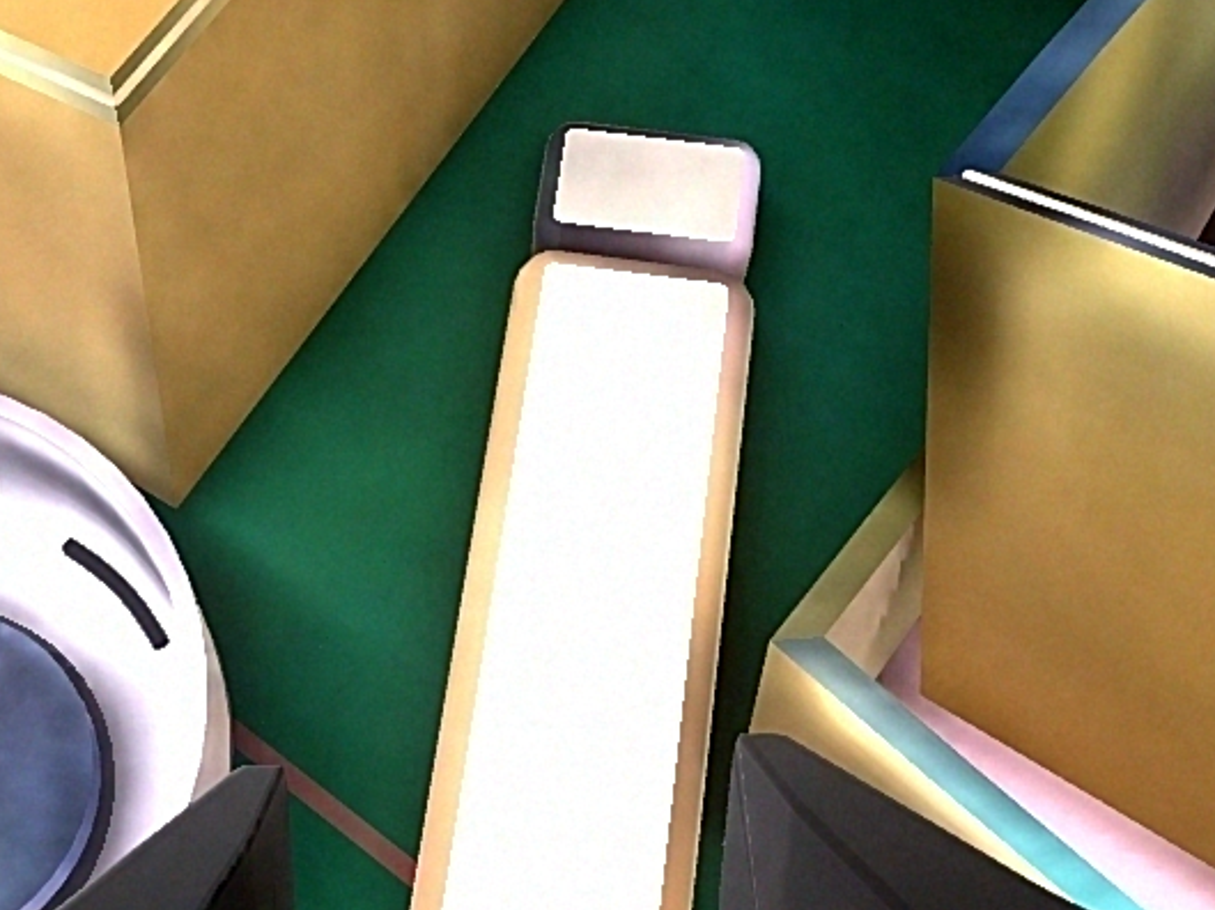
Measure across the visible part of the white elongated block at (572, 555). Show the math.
Physical size ≈ 2.5 cm
Opposite edges: (471, 540), (725, 579)
Apparent size = √((725 - 471)² + (579 - 540)²) = 257 px
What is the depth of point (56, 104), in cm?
12.9
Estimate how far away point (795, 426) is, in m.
0.18
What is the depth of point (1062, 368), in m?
0.11
